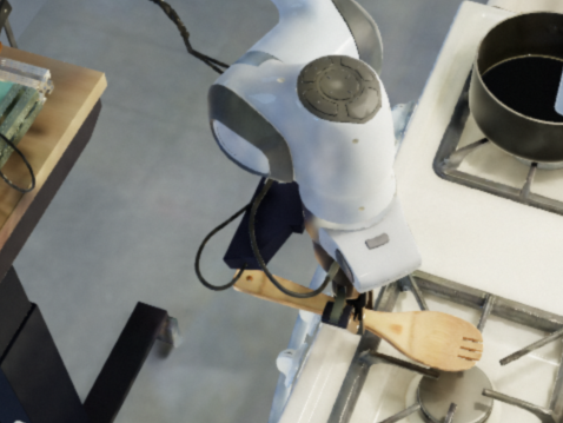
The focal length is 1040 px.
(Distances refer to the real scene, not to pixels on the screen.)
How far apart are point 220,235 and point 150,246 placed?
161 millimetres

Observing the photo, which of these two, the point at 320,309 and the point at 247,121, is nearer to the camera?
the point at 247,121

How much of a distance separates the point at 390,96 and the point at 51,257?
2.985ft

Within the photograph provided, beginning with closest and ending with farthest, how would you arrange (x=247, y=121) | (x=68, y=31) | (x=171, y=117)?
(x=247, y=121), (x=171, y=117), (x=68, y=31)

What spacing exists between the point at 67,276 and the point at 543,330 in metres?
1.376

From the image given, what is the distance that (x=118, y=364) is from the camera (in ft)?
6.824

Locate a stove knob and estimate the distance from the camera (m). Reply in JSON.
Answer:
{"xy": [292, 361], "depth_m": 1.198}

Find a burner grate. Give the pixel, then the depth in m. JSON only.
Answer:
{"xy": [548, 416], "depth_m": 1.074}

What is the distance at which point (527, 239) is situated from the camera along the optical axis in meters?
1.231

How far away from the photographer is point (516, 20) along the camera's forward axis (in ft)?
4.241

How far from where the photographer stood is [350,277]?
917 mm

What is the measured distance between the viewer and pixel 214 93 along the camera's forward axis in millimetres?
905

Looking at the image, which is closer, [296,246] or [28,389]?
[28,389]

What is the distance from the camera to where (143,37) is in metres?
2.729

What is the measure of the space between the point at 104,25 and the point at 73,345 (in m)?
0.957

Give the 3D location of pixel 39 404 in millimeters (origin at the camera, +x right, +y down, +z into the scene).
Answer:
(-405, 323, 1737)

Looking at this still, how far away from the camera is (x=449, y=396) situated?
3.656 feet

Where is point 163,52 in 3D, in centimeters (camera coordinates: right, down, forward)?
(-30.7, -41.2, 269.4)

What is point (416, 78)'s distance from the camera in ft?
8.545

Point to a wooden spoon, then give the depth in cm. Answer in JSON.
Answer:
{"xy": [443, 335], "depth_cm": 109.9}
